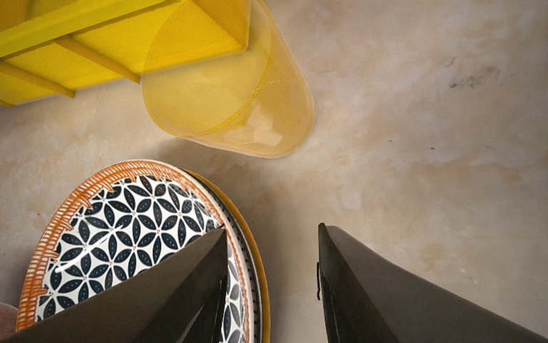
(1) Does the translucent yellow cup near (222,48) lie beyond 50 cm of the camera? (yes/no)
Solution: no
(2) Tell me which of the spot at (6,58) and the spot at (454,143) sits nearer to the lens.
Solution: The spot at (454,143) is closer to the camera.
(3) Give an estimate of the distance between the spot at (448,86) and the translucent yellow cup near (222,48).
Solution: They're about 14.4 cm apart.
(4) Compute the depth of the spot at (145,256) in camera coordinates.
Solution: Close to 25.1 cm.
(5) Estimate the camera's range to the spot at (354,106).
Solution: I'd say 23.0 cm.
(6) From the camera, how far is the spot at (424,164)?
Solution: 20.3 cm.
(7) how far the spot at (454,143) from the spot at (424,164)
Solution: It comes to 2.0 cm.
